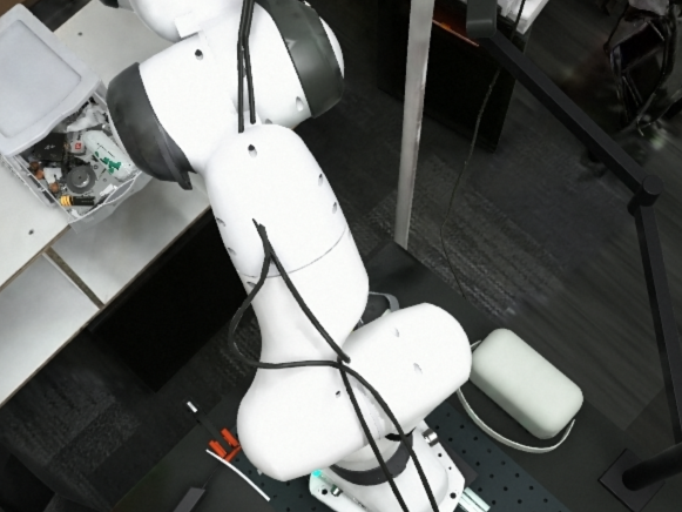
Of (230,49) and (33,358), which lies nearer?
(230,49)

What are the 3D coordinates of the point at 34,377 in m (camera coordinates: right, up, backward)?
(-0.765, -0.304, -2.160)

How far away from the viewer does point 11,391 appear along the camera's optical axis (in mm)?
1592

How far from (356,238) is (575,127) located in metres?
1.19

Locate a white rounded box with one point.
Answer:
[537, 402]

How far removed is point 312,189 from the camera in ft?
2.40

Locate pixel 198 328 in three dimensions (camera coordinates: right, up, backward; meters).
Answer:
(-0.339, -0.173, -2.066)

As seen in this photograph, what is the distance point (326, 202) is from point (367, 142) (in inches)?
64.89

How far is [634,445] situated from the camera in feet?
4.04

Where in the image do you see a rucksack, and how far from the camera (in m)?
(650,33), 2.189 m

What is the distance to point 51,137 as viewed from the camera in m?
1.28

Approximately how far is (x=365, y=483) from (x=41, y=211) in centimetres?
69.7

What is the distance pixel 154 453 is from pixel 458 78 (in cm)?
118.0

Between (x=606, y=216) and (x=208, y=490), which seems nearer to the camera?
(x=208, y=490)

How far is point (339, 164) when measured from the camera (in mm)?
2350

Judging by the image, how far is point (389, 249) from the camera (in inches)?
53.49

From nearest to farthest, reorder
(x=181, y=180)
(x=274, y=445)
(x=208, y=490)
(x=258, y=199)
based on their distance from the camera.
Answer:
(x=258, y=199) → (x=181, y=180) → (x=274, y=445) → (x=208, y=490)

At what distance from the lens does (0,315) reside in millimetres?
1649

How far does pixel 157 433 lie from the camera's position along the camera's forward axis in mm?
2094
